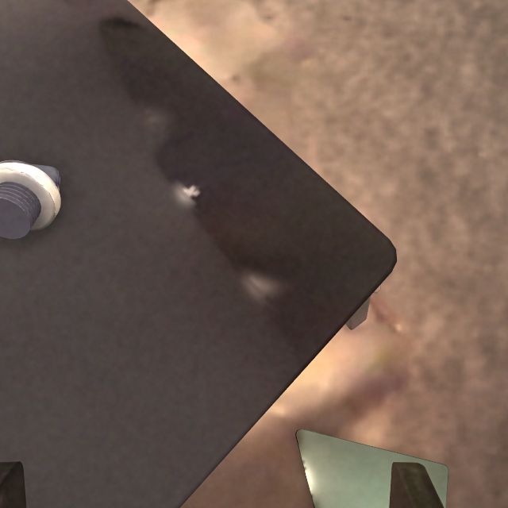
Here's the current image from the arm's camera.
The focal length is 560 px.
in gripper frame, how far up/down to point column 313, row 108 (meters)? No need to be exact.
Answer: 0.11 up
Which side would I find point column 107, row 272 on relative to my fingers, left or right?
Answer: left
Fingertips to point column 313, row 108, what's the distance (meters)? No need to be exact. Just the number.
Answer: 0.38
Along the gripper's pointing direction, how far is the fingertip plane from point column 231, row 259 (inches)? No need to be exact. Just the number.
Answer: 4
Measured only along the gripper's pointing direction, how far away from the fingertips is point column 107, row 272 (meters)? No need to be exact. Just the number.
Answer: 0.09
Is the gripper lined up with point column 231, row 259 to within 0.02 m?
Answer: nope
